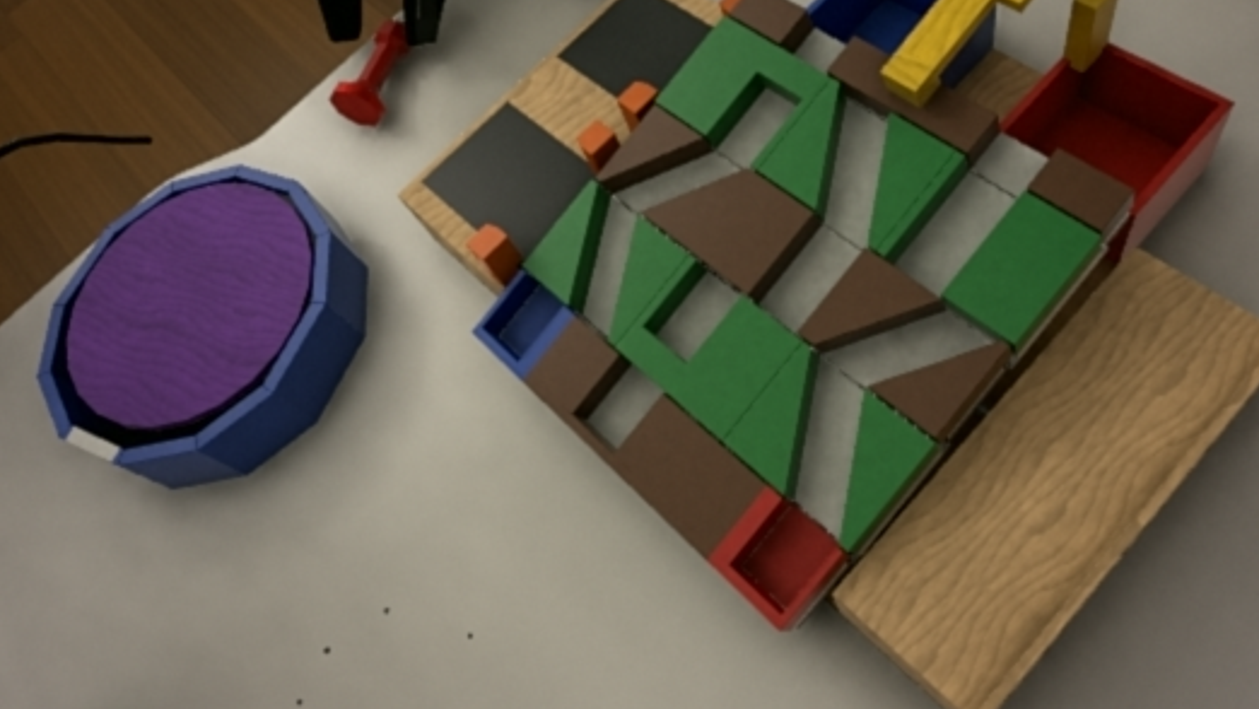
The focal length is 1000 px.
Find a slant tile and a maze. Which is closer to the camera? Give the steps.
Slant tile: at (811, 440), depth ≈ 36.1 cm
Maze: at (1050, 538), depth ≈ 32.6 cm
Compare the depths: 32.6 < 36.1
Answer: maze
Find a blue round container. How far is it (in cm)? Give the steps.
Pixel: (157, 454)
Endpoints: (125, 469), (289, 178)
Size in pixels = √((289 − 125)² + (469 − 178)²) = 334 px
True size ≈ 15.0 cm
Depth = focal length × true size ÷ size in pixels = 1000 × 15.0 ÷ 334 = 44.9 cm
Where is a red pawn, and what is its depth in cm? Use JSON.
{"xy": [360, 107], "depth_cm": 53.1}
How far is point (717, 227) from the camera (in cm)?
38.7
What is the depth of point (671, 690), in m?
0.372
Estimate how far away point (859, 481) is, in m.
0.336
